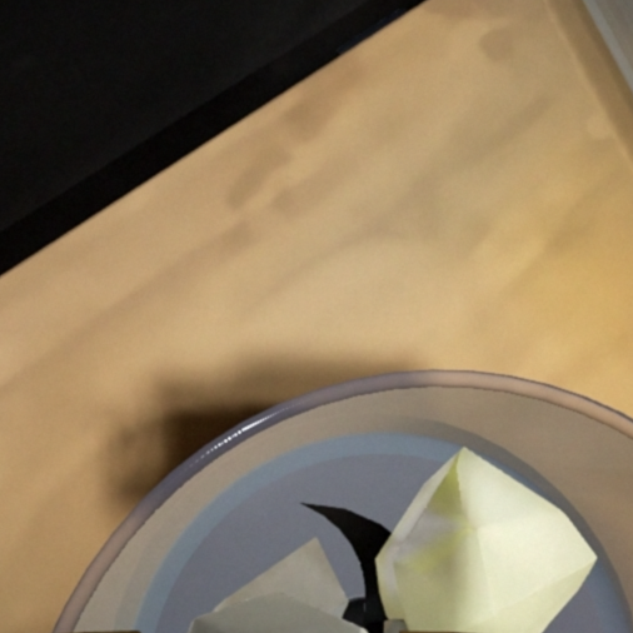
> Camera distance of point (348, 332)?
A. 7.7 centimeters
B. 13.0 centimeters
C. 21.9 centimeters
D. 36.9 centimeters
C
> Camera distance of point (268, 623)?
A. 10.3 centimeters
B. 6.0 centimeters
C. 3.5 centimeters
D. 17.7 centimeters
A
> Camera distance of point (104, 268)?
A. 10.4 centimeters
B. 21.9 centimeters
B
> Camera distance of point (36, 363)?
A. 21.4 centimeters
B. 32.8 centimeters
A
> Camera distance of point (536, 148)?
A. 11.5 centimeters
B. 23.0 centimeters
B
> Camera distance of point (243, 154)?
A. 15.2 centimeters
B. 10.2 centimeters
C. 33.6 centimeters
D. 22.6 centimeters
D
